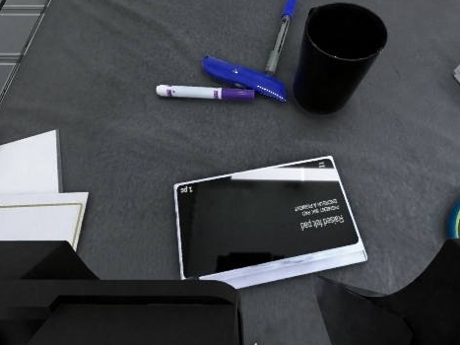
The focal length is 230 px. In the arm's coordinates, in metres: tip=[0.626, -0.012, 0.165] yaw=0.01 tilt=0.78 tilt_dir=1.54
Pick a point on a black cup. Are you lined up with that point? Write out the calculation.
Black cup: at (326, 60)
Spot straight below the gripper: (254, 272)
Error right in the image ≈ 0.073 m
Error up in the image ≈ 0.194 m
Image right, in the arm's axes = (cos(yaw), sin(yaw)) = (cos(0.01), sin(0.01)) = (1.000, 0.010)
Image up, in the arm's axes = (-sin(yaw), cos(yaw)) = (-0.010, 1.000)
Move = error right × image right + error up × image up = 0.073 × (1.000, 0.010) + 0.194 × (-0.010, 1.000) = (0.071, 0.195) m
New position = tip + move = (0.626, -0.012) + (0.071, 0.195) = (0.697, 0.183) m
Distance to move = √(0.071² + 0.195²) = 0.208 m
Lined up (within 0.02 m)? 0.208 ≥ 0.02, so no
